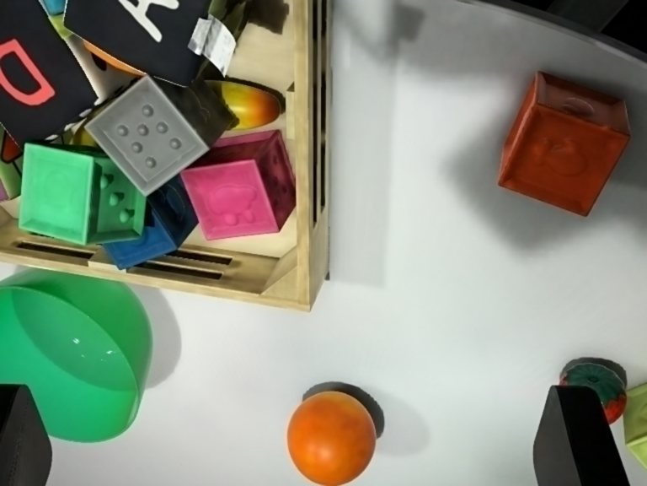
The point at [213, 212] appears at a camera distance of 50.2 cm.
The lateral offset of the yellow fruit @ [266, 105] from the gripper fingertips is 3.0 cm left.
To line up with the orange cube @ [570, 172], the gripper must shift right.
